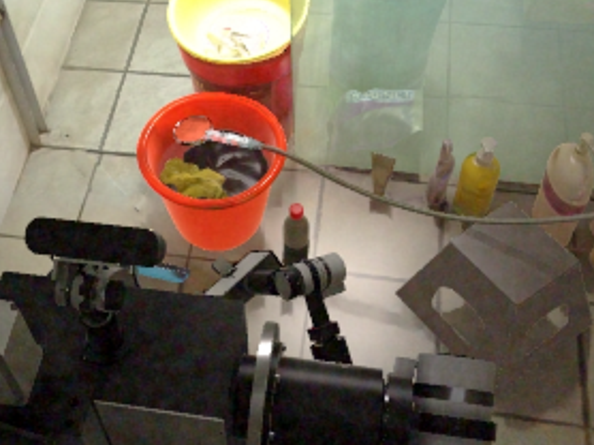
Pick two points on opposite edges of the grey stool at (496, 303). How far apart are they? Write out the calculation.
Actual size ≈ 33.2 cm
Opposite edges: (448, 349), (561, 244)
Apparent size = √((561 - 448)² + (349 - 244)²) = 154 px
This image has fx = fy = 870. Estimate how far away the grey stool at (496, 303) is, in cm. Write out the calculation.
Distance from the camera = focal length · actual size / apparent size = 870 · 33.2 / 154 = 187.6 cm
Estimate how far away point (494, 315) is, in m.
1.778
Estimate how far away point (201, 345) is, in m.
1.084
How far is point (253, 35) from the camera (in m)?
2.051
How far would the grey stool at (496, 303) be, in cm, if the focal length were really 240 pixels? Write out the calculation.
Distance from the camera = focal length · actual size / apparent size = 240 · 33.2 / 154 = 51.7 cm
